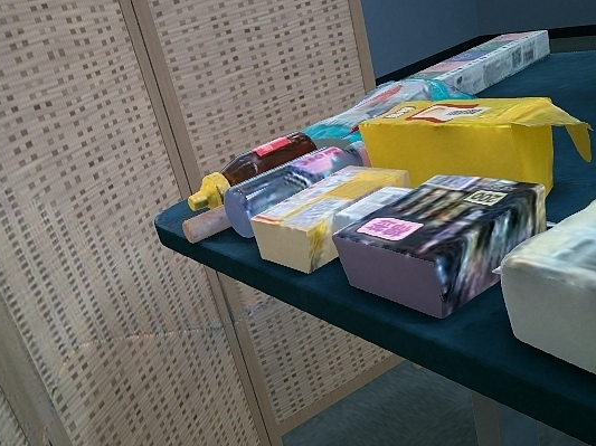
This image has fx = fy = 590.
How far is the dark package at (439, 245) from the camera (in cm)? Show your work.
Real size ≈ 14.3 cm
Edges: (363, 289), (544, 187)
Apparent size = √((544 − 363)² + (289 − 187)²) = 208 px
Distance = focal length × real size / apparent size = 590 × 14.3 / 208 = 40.6 cm
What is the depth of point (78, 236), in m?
0.90
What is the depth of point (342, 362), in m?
1.44
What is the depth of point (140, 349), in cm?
100.6
